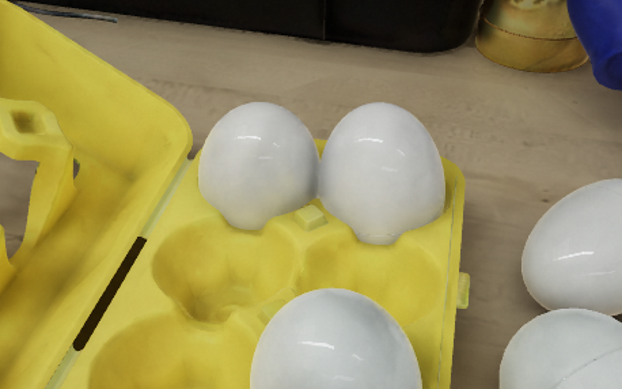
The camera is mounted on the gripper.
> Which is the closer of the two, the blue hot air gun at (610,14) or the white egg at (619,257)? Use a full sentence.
The nearer to the camera, of the blue hot air gun at (610,14) and the white egg at (619,257), is the white egg.
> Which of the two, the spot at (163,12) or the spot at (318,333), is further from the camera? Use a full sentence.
Looking at the spot at (163,12) and the spot at (318,333), the one further back is the spot at (163,12).
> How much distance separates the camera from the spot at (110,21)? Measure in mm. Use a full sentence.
The camera sees the spot at (110,21) at a depth of 472 mm.
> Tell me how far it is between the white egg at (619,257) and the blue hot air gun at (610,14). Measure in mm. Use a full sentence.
distance from the white egg at (619,257) to the blue hot air gun at (610,14) is roughly 128 mm
